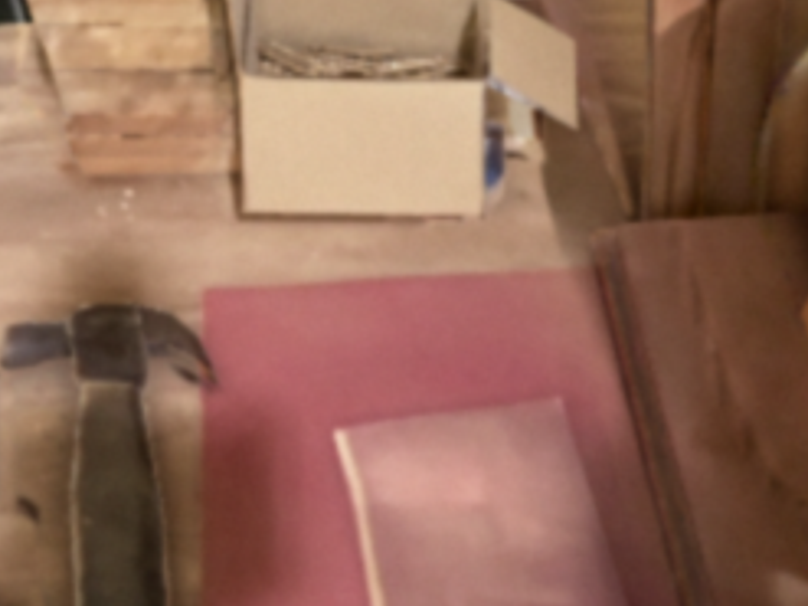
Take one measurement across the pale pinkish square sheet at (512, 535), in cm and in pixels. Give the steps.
True size ~ 11.5 cm
Endpoints: (363, 567), (597, 517)
Size in pixels = sqrt((597 - 363)**2 + (567 - 517)**2) = 239 px
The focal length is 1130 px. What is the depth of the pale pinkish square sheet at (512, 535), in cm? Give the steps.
Depth = focal length * true size / size in pixels = 1130 * 11.5 / 239 = 54.4 cm
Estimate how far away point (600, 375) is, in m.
0.590
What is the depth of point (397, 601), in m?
0.516
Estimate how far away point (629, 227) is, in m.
0.610
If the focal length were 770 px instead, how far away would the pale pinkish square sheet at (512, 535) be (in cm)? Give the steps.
Depth = focal length * true size / size in pixels = 770 * 11.5 / 239 = 37.1 cm
